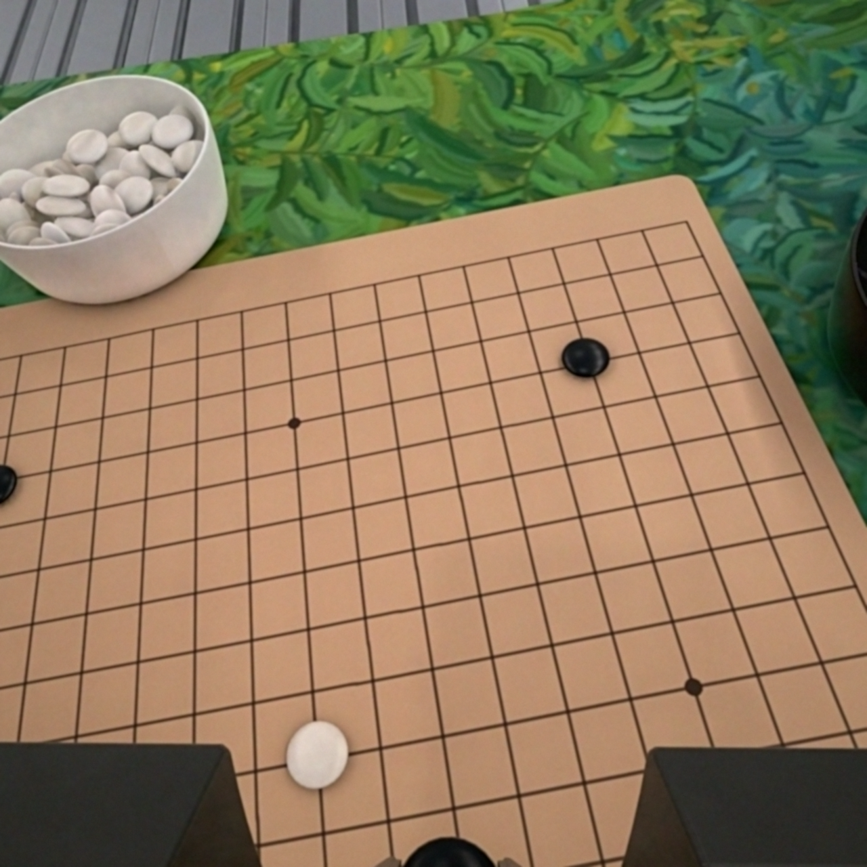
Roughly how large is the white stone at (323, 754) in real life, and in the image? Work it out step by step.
Physical size ≈ 2.2 cm
Edge pixels: (287, 754), (347, 754)
Size in the image = 347 − 287 = 60 px
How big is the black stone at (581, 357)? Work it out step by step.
Physical size ≈ 2.2 cm
Edge pixels: (560, 357), (610, 357)
Size in the image = 610 − 560 = 50 px
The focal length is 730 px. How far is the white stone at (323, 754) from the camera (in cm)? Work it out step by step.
Distance from the camera = focal length × physical size ÷ size in the image = 730 × 2.2 ÷ 60 = 26.8 cm
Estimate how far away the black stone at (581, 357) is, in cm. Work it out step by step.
Distance from the camera = focal length × physical size ÷ size in the image = 730 × 2.2 ÷ 50 = 32.1 cm
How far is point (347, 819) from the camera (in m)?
0.248
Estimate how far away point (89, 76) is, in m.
0.484
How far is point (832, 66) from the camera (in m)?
0.412
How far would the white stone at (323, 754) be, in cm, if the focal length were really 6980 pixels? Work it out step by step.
Distance from the camera = focal length × physical size ÷ size in the image = 6980 × 2.2 ÷ 60 = 255.9 cm
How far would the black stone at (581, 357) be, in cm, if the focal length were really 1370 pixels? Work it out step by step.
Distance from the camera = focal length × physical size ÷ size in the image = 1370 × 2.2 ÷ 50 = 60.3 cm
